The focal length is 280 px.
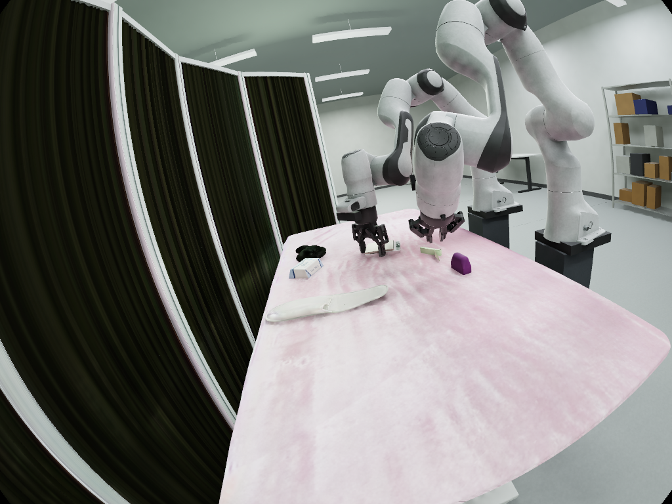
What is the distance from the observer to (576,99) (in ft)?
1.451

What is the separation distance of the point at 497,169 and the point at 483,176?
0.699 m

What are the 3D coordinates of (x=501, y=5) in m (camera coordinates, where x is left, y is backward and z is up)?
(-0.362, -0.375, 0.538)

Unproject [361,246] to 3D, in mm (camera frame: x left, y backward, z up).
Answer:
(-85, -953, 19)

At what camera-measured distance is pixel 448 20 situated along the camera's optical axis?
0.421m

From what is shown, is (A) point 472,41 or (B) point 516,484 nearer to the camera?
(A) point 472,41

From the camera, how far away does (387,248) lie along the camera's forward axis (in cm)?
90.5

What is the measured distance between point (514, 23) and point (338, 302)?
787 millimetres

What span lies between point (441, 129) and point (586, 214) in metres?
0.565

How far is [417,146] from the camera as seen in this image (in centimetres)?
40.6

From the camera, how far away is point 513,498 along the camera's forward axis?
0.543 meters

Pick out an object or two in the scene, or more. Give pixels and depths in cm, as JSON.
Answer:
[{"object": "white slipper", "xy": [338, 303], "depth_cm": 64.8}]

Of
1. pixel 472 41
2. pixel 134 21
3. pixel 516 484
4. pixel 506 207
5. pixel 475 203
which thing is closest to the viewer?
pixel 472 41

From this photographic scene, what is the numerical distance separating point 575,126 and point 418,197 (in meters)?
0.461

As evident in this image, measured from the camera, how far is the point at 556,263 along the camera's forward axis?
2.083 feet

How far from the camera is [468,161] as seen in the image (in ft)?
1.504

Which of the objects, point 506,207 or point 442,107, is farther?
point 506,207

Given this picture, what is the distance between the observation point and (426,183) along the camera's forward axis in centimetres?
44.5
